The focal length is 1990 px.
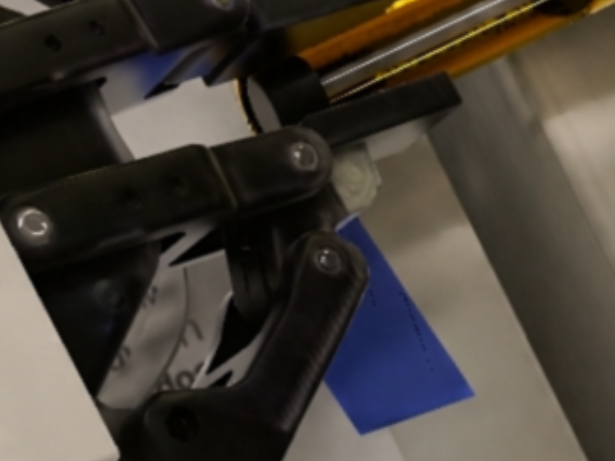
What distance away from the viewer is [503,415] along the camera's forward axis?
0.396 meters

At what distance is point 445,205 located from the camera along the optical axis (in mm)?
405

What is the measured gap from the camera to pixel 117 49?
317mm

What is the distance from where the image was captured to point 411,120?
356 millimetres

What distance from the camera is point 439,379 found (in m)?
0.395

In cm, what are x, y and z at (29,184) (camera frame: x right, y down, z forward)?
(-4.2, -0.7, 30.6)

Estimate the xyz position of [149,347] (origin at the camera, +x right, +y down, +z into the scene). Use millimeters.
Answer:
(-30, 23, 389)

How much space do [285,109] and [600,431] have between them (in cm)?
12.5

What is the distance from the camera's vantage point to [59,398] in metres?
0.190

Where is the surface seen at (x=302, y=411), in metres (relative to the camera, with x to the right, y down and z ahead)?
(-0.001, 0.028, 0.312)

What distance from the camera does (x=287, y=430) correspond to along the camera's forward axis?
0.309 meters

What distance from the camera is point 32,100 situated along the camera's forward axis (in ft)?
1.018

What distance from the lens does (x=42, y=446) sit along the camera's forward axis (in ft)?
0.605
